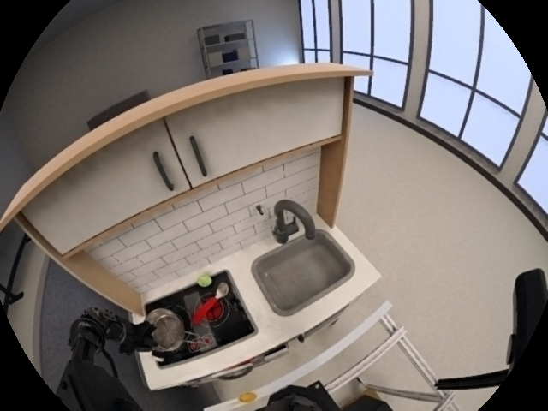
<question>What distance is the spoon seen at [202, 311] from the camera at?
Options: 41 cm | 9 cm | 19 cm | 89 cm</question>
<answer>41 cm</answer>
<question>What distance is the silver metal saucepan seen at [174, 327] from the camera at?
Options: 66 cm | 34 cm</question>
<answer>34 cm</answer>
<question>What distance is pixel [348, 294] from the camera at?
Options: 43 cm | 69 cm</question>
<answer>43 cm</answer>
<question>What distance is pixel [310, 124] from the camera at?
Options: 32 cm | 14 cm | 48 cm | 21 cm</question>
<answer>32 cm</answer>
<question>What distance is pixel [271, 104] from the camera at?
Options: 52 cm | 26 cm</question>
<answer>26 cm</answer>
<question>What distance is pixel [239, 343] from the camera at?
Options: 14 cm | 23 cm | 37 cm</question>
<answer>37 cm</answer>
<question>Which is nearer to the camera, would you say: pixel [297, 323] or pixel [106, 156]?
Options: pixel [297, 323] | pixel [106, 156]</question>
<answer>pixel [106, 156]</answer>
